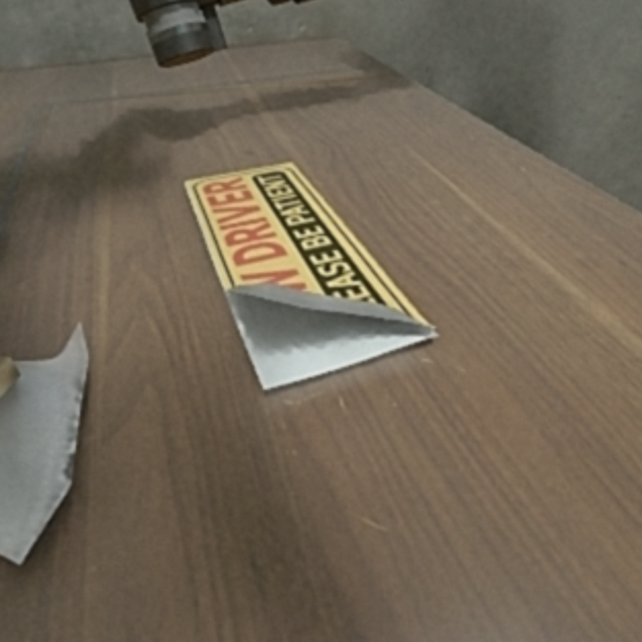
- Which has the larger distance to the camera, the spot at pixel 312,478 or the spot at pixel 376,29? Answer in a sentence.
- The spot at pixel 376,29 is farther.
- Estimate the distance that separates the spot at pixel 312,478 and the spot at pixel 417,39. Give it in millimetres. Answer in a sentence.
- My estimate is 976 mm.
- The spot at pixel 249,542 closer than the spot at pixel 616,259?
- Yep
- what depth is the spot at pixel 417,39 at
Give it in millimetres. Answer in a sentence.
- It's 957 mm away.
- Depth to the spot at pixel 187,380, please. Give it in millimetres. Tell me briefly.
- About 262 mm.
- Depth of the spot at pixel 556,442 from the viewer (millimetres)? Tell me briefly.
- 218 mm from the camera.
